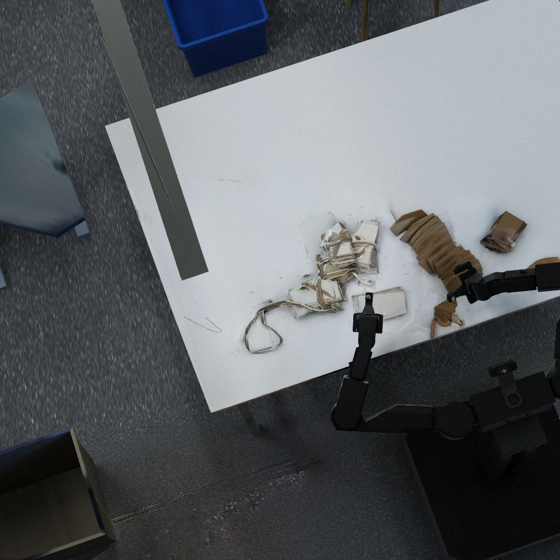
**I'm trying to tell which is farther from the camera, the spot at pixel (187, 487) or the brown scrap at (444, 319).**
In this photo, of the spot at pixel (187, 487) and the brown scrap at (444, 319), the more distant one is the spot at pixel (187, 487).

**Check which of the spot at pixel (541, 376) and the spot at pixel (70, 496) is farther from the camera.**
Of the spot at pixel (541, 376) and the spot at pixel (70, 496), the one sitting further away is the spot at pixel (70, 496).

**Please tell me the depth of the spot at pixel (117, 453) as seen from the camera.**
The camera depth at the spot at pixel (117, 453) is 5.31 meters.

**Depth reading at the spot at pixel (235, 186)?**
Seen from the camera, the spot at pixel (235, 186) lies at a depth of 4.70 meters.

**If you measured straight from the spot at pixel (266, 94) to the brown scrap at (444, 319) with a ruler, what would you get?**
The distance separating the spot at pixel (266, 94) and the brown scrap at (444, 319) is roughly 1.12 meters.

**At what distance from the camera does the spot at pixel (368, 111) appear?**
Relative to the camera, the spot at pixel (368, 111) sits at a depth of 4.76 meters.

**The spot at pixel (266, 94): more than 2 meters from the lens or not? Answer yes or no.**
Yes

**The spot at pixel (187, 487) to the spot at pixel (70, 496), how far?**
The real-world distance between the spot at pixel (187, 487) and the spot at pixel (70, 496) is approximately 0.49 meters.

